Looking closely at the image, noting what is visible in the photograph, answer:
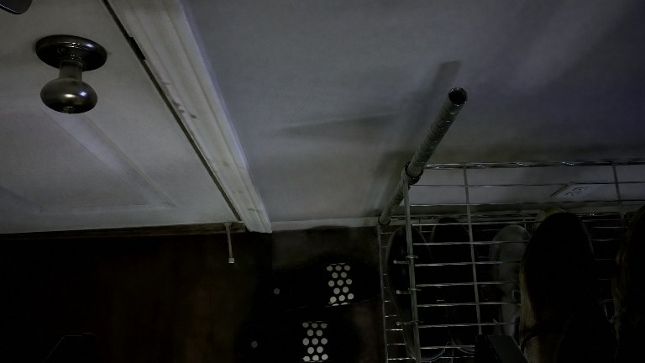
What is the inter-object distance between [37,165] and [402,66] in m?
0.621

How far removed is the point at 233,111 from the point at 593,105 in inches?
18.97

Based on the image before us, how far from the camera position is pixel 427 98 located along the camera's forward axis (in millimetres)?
762

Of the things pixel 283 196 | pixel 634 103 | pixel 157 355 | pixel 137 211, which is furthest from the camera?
pixel 157 355

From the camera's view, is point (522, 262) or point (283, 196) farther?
point (283, 196)

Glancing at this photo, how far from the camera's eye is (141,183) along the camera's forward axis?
1116mm

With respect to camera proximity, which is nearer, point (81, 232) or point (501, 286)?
point (501, 286)

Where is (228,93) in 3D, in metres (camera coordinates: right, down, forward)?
(-0.111, -0.104, 0.711)

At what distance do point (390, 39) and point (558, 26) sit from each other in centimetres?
16.6

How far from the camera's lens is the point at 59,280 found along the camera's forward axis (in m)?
1.482

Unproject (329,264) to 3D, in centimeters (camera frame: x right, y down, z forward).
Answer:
(1.7, 20.2, 147.0)

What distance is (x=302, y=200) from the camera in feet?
4.119

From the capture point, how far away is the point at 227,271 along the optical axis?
149.0cm

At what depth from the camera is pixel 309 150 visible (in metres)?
0.936

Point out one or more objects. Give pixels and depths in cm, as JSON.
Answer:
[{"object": "slide sandal", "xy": [341, 275], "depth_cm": 143.1}, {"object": "brown shoe", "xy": [559, 319], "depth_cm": 80.6}, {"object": "shoe rack", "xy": [438, 132], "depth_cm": 73.4}]

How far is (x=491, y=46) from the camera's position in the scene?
635 millimetres

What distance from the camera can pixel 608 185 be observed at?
4.134 feet

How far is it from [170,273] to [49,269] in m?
0.301
